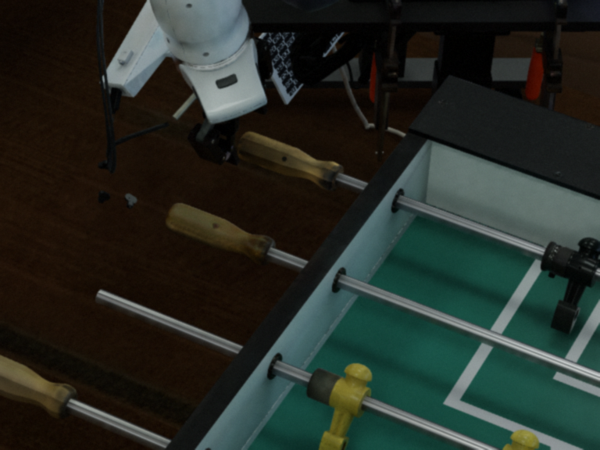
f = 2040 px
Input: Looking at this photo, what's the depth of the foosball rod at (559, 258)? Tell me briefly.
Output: Its depth is about 222 centimeters.
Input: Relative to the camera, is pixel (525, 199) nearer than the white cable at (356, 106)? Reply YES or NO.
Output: YES
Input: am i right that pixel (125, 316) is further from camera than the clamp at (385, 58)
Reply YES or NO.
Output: YES
